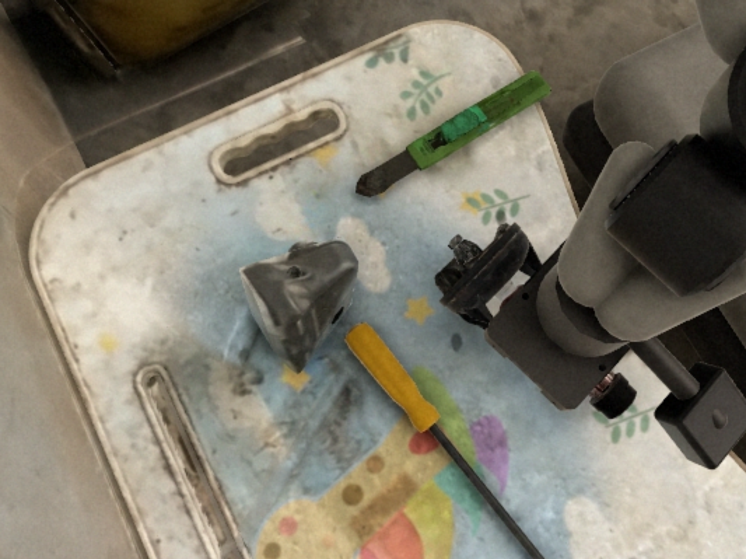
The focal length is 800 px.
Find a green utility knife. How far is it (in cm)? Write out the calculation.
Pixel: (434, 146)
Opposite edges: (356, 193), (544, 79)
Size in pixels = √((544 − 356)² + (193 − 79)²) = 220 px
Real size ≈ 17.3 cm
Distance = focal length × real size / size in pixels = 800 × 17.3 / 220 = 62.9 cm
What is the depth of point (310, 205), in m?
0.590
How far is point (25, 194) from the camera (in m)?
0.694
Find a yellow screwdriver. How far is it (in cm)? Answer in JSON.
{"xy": [368, 349], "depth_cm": 53.7}
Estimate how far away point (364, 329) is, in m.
0.542
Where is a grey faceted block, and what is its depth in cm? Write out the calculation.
Pixel: (305, 279)
Opposite edges: (259, 325), (355, 282)
Size in pixels = √((355 − 259)² + (325 − 282)²) = 105 px
Real size ≈ 7.2 cm
Distance = focal length × real size / size in pixels = 800 × 7.2 / 105 = 54.9 cm
